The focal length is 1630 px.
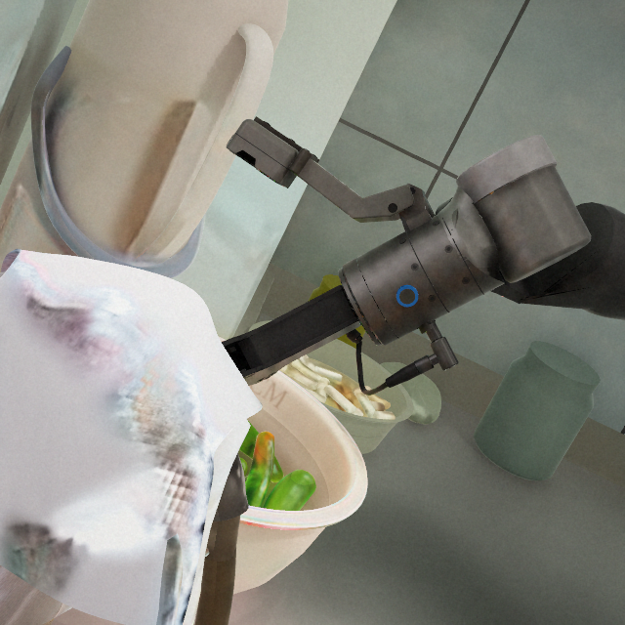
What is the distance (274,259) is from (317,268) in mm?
46

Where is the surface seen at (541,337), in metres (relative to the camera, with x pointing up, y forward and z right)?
(-0.026, 1.699, 0.239)

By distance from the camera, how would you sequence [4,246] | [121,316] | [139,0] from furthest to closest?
1. [4,246]
2. [139,0]
3. [121,316]

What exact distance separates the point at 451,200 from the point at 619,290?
126mm

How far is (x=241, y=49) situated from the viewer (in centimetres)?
122.8

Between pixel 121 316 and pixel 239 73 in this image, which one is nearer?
pixel 121 316

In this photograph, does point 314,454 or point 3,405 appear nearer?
point 3,405

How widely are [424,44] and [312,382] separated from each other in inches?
14.38

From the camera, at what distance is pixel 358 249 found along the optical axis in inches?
66.53

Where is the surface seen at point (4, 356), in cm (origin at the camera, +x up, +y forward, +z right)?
(-1.7, 62.1, -11.7)

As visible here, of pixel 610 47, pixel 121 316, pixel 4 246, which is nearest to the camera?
pixel 121 316

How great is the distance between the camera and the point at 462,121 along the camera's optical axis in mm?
1634

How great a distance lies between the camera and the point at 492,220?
0.98 metres

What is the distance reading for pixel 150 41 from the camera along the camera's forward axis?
1211mm

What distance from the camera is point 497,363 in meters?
1.71

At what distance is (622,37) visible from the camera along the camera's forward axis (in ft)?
5.22

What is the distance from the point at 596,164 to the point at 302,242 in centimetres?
31.1

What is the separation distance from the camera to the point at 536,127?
1628 mm

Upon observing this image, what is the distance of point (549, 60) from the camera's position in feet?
5.26

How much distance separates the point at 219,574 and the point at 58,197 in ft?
2.06

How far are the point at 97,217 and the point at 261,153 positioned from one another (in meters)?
0.28

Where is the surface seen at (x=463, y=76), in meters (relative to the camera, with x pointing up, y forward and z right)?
(0.234, 1.620, 0.150)

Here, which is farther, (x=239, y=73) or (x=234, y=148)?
(x=239, y=73)
